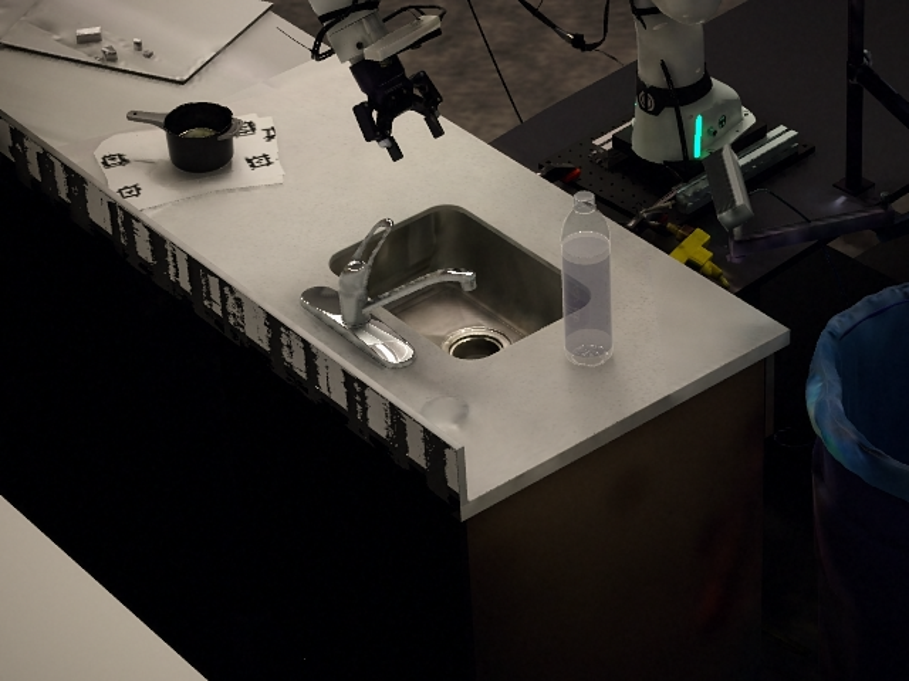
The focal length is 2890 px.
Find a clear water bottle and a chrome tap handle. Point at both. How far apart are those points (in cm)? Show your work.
Clear water bottle: at (587, 302), depth ≈ 421.8 cm
Chrome tap handle: at (358, 287), depth ≈ 434.5 cm
Gap across the image ≈ 33.9 cm
Depth gap = 434.5 − 421.8 = 12.7 cm
Total distance = √(gap across the image² + depth gap²) = √(33.9² + 12.7²) = 36.2 cm
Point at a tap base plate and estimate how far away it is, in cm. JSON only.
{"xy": [375, 342], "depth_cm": 434.9}
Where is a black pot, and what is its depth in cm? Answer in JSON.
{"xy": [179, 149], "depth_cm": 475.7}
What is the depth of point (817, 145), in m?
5.024
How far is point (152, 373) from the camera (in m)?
4.822
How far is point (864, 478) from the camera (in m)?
4.165
